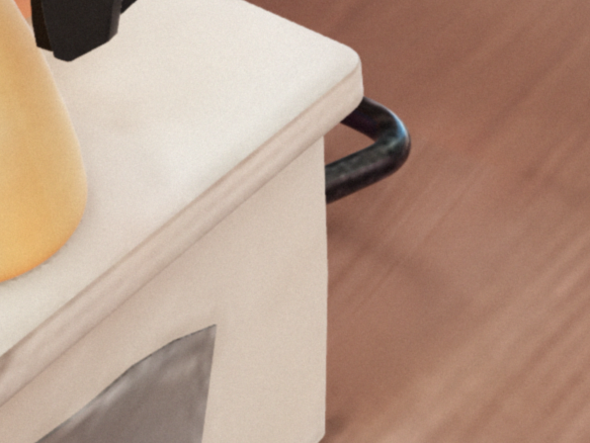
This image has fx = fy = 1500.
Query: Is the spot at (517, 92) nearer the camera than the spot at (258, 181) is?
(A) No
(B) Yes
Result: (A)
Query: Does the camera see the spot at (26, 363) from a shorter distance than the spot at (570, 75)?
(A) Yes
(B) No
Result: (A)
Query: From the spot at (258, 181), how far is the spot at (517, 92)?
(A) 27.7 centimetres
(B) 18.0 centimetres
Result: (B)
Query: How much farther than the spot at (149, 310) is the spot at (383, 149) from the camera?
(A) 8.5 centimetres
(B) 12.3 centimetres
Result: (A)
